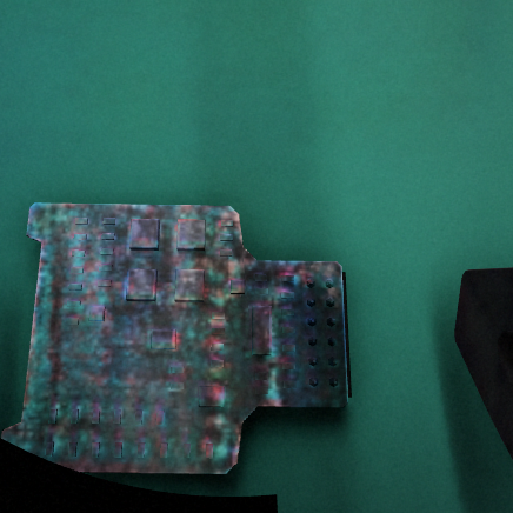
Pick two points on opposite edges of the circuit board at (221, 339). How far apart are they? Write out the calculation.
True span: about 6.5 cm
Endpoints: (30, 337), (349, 341)
Span in the image = sqrt((349 - 30)^2 + (341 - 337)^2) = 319 px
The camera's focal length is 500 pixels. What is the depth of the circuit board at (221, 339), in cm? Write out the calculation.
Distance = focal length * true span / span in the image = 500 * 6.5 / 319 = 10.2 cm
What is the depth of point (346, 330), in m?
0.105
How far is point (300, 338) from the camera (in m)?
0.103
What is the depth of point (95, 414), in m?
0.098
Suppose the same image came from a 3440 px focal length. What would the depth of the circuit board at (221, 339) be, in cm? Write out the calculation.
Distance = focal length * true span / span in the image = 3440 * 6.5 / 319 = 70.1 cm
